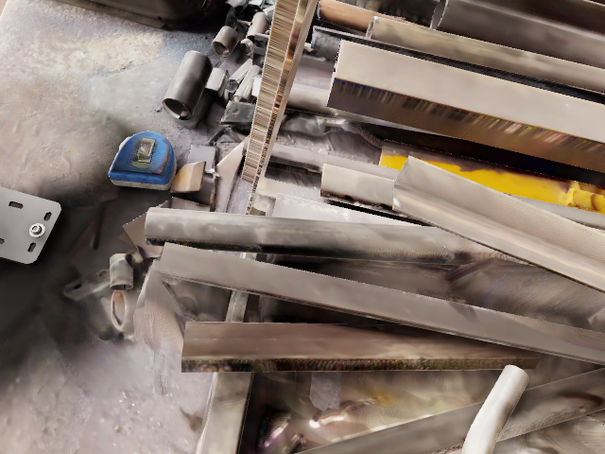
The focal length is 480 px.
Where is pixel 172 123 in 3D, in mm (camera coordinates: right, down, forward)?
(-151, -120, 560)

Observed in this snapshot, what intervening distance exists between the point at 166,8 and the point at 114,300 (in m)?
0.36

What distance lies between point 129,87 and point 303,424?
0.42 meters

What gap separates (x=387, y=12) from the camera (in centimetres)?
64.7

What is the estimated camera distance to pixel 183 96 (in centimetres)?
53.5

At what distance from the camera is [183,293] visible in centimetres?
44.8

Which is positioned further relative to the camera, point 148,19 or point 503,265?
point 148,19

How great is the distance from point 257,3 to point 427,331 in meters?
0.45

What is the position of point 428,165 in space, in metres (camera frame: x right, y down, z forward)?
(0.103, -0.050, 0.395)

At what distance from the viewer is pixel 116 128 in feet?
1.81

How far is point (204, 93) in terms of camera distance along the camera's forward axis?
22.85 inches

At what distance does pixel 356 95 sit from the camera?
0.50 meters

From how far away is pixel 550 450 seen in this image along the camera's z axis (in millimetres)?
439

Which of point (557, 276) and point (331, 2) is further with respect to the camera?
point (331, 2)

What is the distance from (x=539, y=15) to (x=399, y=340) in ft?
1.53

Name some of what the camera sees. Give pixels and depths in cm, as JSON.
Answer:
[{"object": "square tube", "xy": [425, 91], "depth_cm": 48.7}, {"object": "angle iron", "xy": [560, 248], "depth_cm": 41.8}, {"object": "long brownish bar", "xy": [254, 351], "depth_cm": 40.8}]

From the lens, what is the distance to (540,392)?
46.4cm

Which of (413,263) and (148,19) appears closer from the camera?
(413,263)
